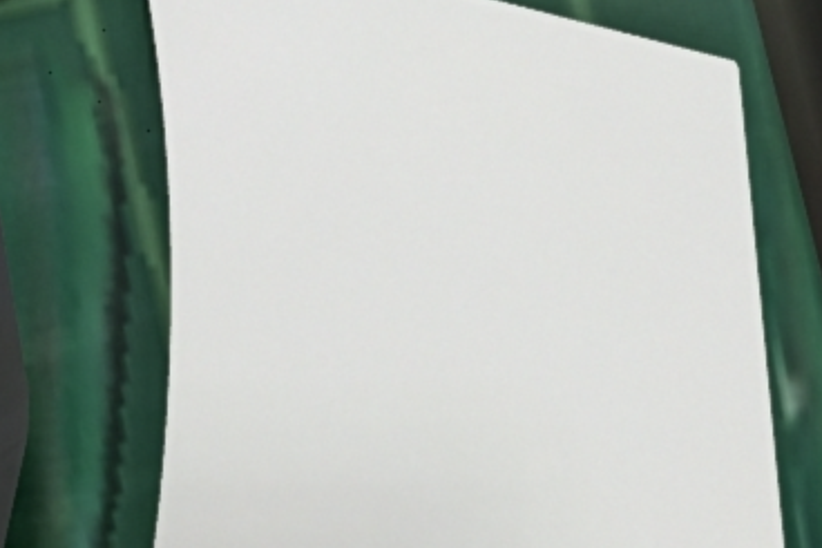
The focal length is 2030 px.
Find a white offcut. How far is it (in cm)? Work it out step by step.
Location: (499, 490)
Edges: (171, 326), (761, 326)
Apparent size = 761 - 171 = 590 px
Actual size ≈ 3.4 cm
Depth = focal length * actual size / apparent size = 2030 * 3.4 / 590 = 11.7 cm
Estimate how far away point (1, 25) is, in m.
0.120
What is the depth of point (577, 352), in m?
0.118
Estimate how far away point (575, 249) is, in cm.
11.7
